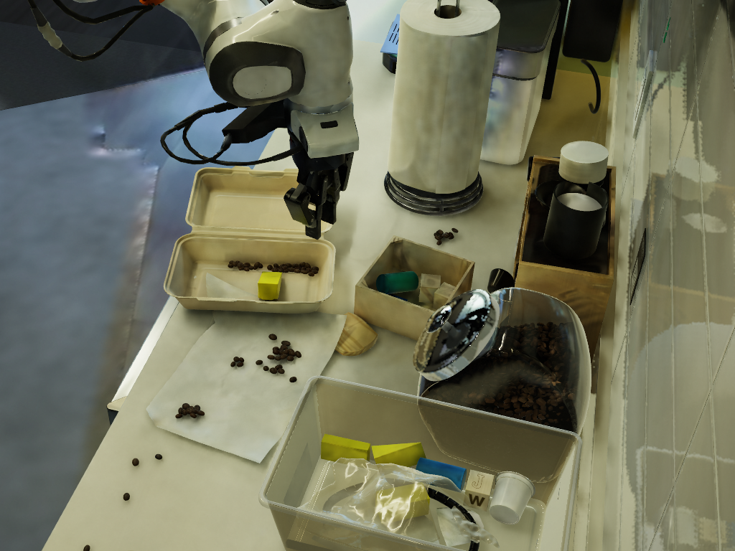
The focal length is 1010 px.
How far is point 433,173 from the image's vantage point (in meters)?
1.600

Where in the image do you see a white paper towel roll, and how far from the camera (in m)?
(433, 156), 1.578 m

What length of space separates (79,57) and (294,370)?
1.649ft

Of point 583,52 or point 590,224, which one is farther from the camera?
point 583,52

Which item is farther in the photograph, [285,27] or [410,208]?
[410,208]

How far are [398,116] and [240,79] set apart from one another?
46.0 cm

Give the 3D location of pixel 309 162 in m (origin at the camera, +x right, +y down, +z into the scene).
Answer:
(-0.074, -0.144, 1.287)

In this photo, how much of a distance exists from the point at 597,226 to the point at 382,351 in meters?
0.353

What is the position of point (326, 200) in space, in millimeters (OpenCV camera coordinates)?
(-57, -104, 1394)

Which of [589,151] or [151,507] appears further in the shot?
[589,151]

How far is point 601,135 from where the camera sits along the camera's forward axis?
1860mm

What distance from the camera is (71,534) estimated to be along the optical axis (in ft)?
3.794

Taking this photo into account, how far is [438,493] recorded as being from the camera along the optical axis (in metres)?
1.202

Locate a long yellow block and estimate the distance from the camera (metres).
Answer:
(356, 448), 1.224 metres

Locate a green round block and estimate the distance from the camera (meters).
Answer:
[393,283], 1.441 meters

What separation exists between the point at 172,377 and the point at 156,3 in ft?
1.584

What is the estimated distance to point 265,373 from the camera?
1.361 m

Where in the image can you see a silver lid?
[473, 323]

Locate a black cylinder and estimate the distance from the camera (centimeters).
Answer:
[573, 229], 122.6 centimeters

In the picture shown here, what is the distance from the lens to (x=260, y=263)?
1.528 meters

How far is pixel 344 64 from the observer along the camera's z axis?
3.938ft

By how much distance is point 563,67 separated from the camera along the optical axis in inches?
80.69
